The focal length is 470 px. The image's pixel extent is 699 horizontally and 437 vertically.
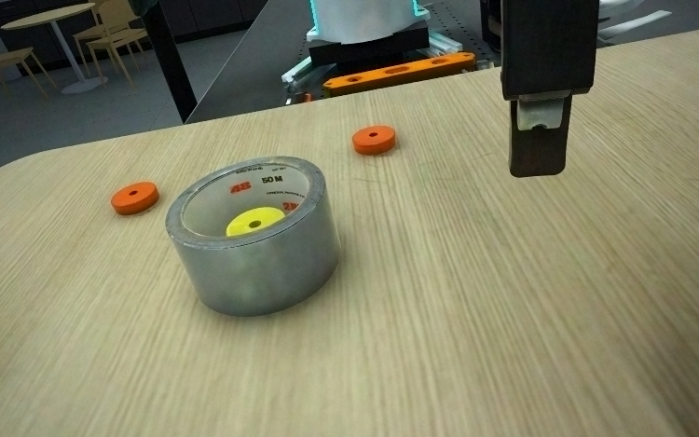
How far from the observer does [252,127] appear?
0.490 meters

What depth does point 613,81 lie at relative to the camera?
42.4 cm

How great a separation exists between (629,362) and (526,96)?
124 millimetres

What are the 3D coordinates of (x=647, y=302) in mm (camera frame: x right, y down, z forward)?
(139, 39, 220)

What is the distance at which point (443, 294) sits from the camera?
9.72 inches

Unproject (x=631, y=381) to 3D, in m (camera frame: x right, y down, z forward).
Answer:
(0.113, 0.065, 0.190)

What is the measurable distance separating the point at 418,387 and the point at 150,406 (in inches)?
4.92

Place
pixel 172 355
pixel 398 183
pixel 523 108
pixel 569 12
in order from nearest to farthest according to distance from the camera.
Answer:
pixel 569 12, pixel 523 108, pixel 172 355, pixel 398 183

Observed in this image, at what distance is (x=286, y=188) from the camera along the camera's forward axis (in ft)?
1.008

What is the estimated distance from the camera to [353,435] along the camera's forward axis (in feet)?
0.629

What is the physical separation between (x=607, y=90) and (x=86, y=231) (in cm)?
44.9

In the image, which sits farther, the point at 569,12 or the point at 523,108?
the point at 523,108

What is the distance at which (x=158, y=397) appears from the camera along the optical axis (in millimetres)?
225

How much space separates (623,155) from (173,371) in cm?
31.3

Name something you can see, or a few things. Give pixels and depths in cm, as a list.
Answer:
- orange disc [363,138]: 39.5 cm
- grey tape roll [258,267]: 23.9 cm

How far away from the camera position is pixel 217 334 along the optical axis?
253 millimetres

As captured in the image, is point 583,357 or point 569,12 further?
point 583,357

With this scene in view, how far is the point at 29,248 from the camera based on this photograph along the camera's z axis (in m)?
0.365
